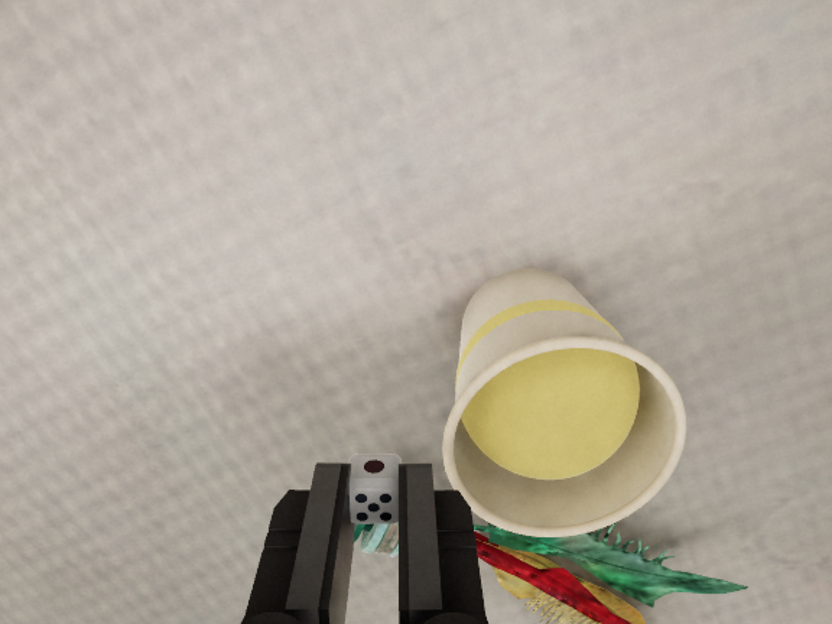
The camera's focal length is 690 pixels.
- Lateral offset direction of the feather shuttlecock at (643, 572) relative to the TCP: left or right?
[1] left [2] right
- [2]
